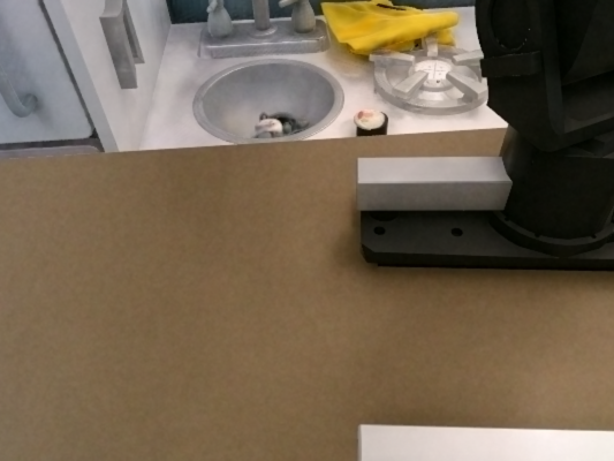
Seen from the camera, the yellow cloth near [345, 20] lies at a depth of 61.8 cm.
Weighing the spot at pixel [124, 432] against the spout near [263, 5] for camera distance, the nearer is the spot at pixel [124, 432].
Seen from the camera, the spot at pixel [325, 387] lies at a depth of 23.4 cm.
